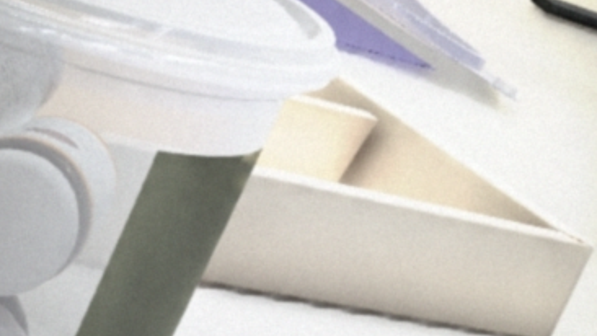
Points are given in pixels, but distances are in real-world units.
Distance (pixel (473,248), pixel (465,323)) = 20 mm
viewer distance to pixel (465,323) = 600 mm
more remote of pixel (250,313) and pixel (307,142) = pixel (307,142)
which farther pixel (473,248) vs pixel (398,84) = pixel (398,84)
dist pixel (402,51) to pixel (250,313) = 387 mm
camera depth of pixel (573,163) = 858 mm
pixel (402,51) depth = 927 mm
